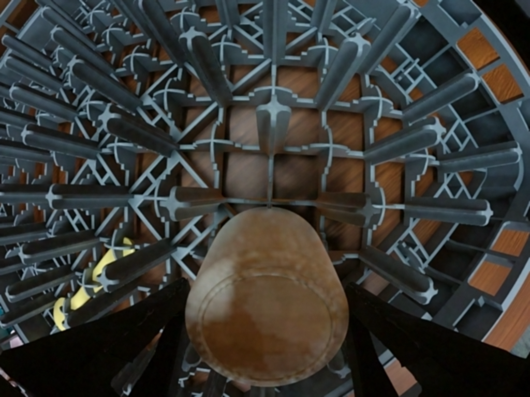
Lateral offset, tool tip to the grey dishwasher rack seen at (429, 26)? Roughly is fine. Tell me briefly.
Something like 13 cm right.
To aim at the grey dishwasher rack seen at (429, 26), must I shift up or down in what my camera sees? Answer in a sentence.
Shift up, then it points at the grey dishwasher rack seen at (429, 26).
